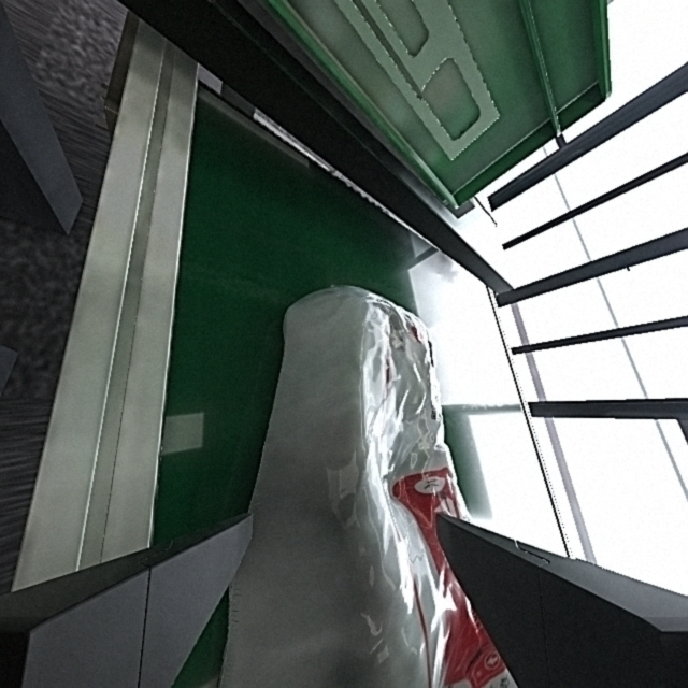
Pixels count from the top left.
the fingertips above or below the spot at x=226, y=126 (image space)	below
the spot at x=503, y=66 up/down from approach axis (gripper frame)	up by 26.8 cm
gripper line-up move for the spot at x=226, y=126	left by 12.8 cm, up by 33.4 cm
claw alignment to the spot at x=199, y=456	left by 9.9 cm, up by 1.2 cm
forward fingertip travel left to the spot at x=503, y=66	0.6 cm
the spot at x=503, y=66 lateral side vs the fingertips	right
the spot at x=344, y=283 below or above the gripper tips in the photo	above
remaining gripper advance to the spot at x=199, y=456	4.5 cm
